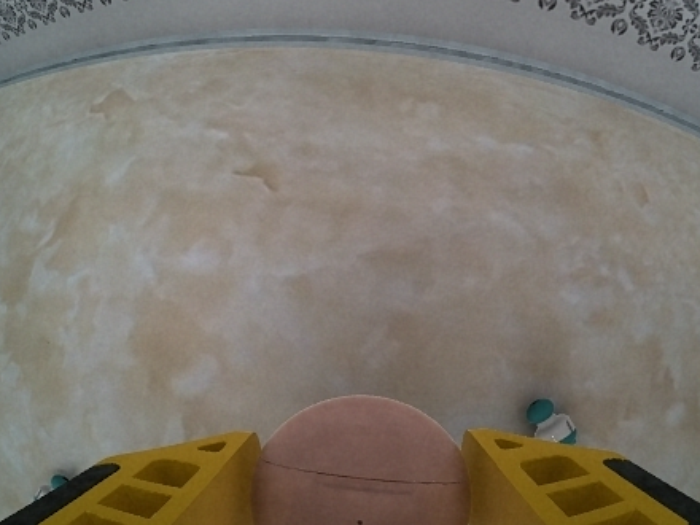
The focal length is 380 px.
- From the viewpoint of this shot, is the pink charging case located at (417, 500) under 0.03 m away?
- No
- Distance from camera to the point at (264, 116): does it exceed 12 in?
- No
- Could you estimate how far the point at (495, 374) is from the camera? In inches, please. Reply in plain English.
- The z-distance from the camera to the point at (495, 374) is 5.8 in.
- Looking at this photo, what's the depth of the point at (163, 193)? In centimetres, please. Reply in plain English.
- In camera coordinates, the point at (163, 193) has a depth of 18.9 cm.
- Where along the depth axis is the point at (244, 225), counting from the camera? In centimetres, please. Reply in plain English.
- The depth of the point at (244, 225) is 17.9 cm.
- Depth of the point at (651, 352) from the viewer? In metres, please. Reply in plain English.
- Looking through the camera, the point at (651, 352) is about 0.144 m away.
